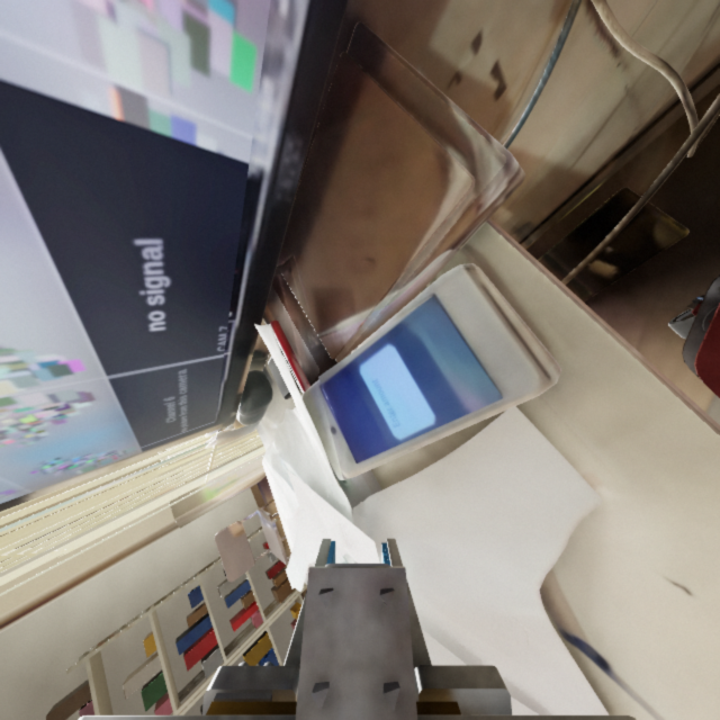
- Give the 3D distance separating the surface at x=182, y=249 and the white paper offcut at x=315, y=523. In metres, please. Digits only.
= 0.333
- Give the 3D distance separating the surface at x=255, y=678 and the surface at x=24, y=448. In metres, please. Digits only.
= 0.286
- Give the 3D distance separating the surface at x=161, y=227 and the surface at x=178, y=15. In metres, please. Digits only.
= 0.082
- Give the 3D distance separating the surface at x=295, y=701 and the surface at x=98, y=108. In metres, please. Digits only.
= 0.212
- How far back from the lens is the white paper offcut at x=315, y=523, in metres? Digits only.
= 0.311
- What's the distance to the surface at x=182, y=249 from the camera position, in metres? Digits only.
= 0.146
- So how far away from us is the surface at x=178, y=15 in this picture, in metres? Digits only.
= 0.084
- Check: the surface at x=161, y=227 nearer than 0.21 meters to camera?
= yes
